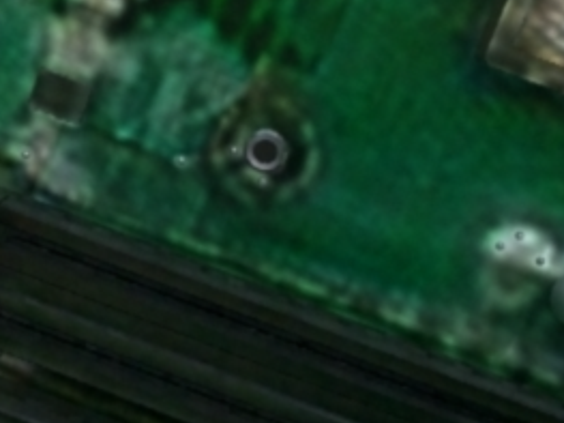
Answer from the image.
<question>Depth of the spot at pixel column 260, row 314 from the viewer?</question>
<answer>around 9.3 centimeters</answer>
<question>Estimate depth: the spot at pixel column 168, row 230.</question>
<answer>around 9.7 centimeters</answer>
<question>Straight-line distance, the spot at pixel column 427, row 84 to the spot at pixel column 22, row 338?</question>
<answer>around 5.0 centimeters</answer>
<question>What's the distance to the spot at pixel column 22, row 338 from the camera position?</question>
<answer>around 9.3 centimeters</answer>
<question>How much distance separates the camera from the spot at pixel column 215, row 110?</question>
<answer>around 9.5 centimeters</answer>
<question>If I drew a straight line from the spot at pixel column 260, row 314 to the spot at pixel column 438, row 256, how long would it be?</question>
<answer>around 2.1 centimeters</answer>
